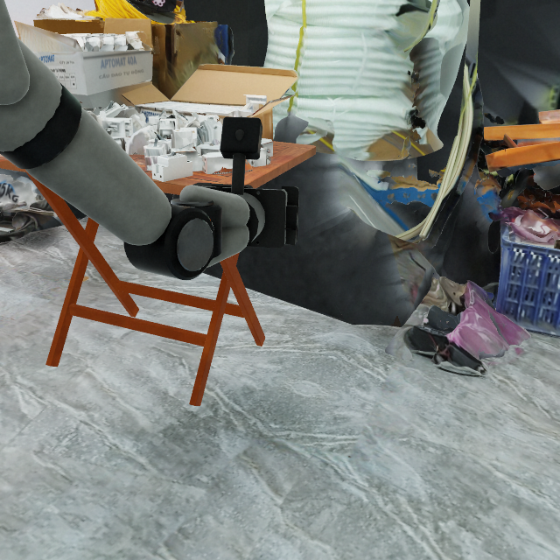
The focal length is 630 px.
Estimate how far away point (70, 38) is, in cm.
127.4
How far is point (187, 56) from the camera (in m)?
1.674
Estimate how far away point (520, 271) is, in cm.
171.8
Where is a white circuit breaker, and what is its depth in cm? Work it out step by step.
Pixel: (178, 162)
Edge pixels: (152, 170), (191, 161)
Size in pixels = √((191 − 152)² + (170 − 161)²) = 40 px
Physical size ≈ 7.5 cm
Depth = focal length × physical size / size in pixels = 630 × 7.5 / 40 = 118.1 cm
